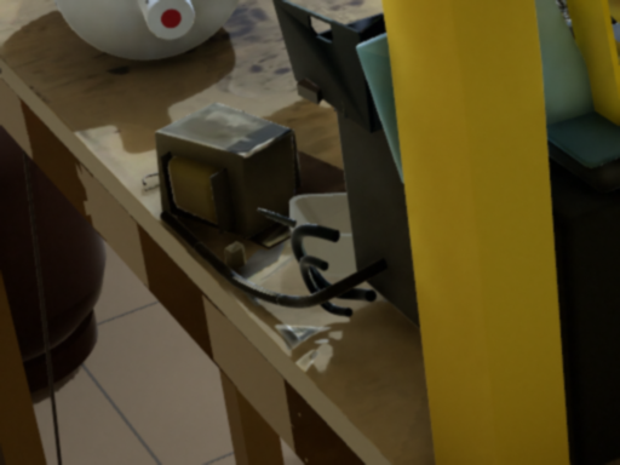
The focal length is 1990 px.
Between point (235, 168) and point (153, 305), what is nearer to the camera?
point (235, 168)

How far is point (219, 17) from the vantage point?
4.111 feet

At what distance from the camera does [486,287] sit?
766 millimetres

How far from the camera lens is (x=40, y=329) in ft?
7.306

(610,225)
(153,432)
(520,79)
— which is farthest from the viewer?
(153,432)

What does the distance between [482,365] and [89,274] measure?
1.506 m

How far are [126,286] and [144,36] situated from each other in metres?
1.241

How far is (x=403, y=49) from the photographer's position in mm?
748

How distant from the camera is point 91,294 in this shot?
227.8 centimetres

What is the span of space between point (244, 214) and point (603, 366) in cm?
29.1

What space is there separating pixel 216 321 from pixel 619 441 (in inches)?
11.29

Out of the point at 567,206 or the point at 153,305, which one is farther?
the point at 153,305

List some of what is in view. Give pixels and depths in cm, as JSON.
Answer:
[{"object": "long yellow bar", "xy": [497, 147], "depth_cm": 73.8}, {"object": "small transformer", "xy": [219, 158], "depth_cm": 103.8}]

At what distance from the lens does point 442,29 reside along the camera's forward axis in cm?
71.5

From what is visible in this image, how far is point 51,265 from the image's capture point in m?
2.202

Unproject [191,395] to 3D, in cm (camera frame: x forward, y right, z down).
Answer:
(224.2, -13.3, 18.3)

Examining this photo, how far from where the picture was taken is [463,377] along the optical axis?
0.807 m

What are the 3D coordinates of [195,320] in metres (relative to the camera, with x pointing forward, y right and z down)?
(1.122, -0.065, 0.050)
